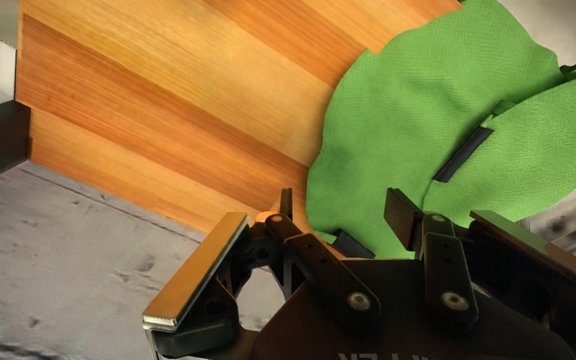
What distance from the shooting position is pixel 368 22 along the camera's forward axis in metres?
0.15

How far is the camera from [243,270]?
11.4cm

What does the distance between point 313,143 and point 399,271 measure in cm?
12.3

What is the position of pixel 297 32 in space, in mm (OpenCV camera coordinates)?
(6, -91, 157)

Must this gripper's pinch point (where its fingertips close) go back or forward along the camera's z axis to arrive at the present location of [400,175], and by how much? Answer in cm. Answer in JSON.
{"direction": "forward", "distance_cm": 3.6}

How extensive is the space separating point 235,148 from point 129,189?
10.2 centimetres

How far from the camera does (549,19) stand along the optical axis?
632 millimetres

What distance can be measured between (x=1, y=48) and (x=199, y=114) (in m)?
0.13

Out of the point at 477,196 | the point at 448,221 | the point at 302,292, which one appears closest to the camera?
the point at 302,292

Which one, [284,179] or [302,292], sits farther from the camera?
[284,179]

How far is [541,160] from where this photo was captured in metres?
0.18

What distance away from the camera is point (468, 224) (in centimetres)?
20.7

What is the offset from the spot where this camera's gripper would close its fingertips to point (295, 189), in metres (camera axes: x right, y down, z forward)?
(-0.027, -0.003, 0.047)

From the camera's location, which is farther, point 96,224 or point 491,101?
point 96,224

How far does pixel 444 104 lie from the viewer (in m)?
0.17

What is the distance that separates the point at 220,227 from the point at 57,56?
169 millimetres

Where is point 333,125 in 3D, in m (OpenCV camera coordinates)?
(0.031, -0.037, 0.174)

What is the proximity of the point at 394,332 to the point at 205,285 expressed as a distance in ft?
0.18

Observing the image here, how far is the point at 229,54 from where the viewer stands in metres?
0.16

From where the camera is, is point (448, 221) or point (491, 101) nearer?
point (448, 221)

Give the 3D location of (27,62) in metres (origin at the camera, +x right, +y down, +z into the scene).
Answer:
(-0.172, -0.077, 0.167)

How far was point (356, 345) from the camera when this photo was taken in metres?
0.06

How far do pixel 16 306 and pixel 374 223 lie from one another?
0.25 m

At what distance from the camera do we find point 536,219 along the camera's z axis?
953mm

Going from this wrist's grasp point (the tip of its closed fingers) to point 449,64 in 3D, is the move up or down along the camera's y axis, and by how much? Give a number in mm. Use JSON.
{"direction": "up", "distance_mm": 83}

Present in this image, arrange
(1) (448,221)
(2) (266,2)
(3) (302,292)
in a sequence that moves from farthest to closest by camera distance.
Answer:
(2) (266,2)
(1) (448,221)
(3) (302,292)

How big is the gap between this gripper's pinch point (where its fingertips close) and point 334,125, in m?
0.05
